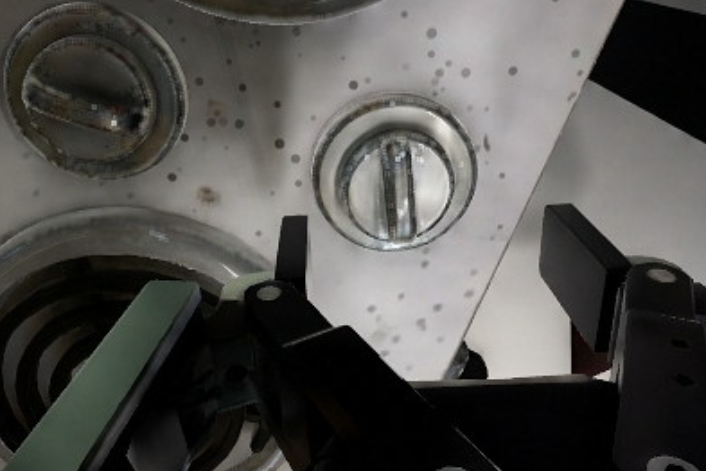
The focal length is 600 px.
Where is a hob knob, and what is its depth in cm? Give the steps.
Location: (78, 114)
Edges: (46, 142), (132, 55)
Apparent size = sqrt((132 - 46)^2 + (142 - 55)^2) = 122 px
True size: about 3.6 cm
Depth = focal length * true size / apparent size = 600 * 3.6 / 122 = 17.7 cm
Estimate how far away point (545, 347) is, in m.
0.936
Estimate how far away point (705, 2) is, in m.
0.723
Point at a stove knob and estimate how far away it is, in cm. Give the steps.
Location: (399, 196)
Edges: (355, 226), (438, 143)
Apparent size = sqrt((438 - 355)^2 + (226 - 143)^2) = 117 px
True size: about 3.6 cm
Depth = focal length * true size / apparent size = 600 * 3.6 / 117 = 18.5 cm
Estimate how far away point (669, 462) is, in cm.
7.0
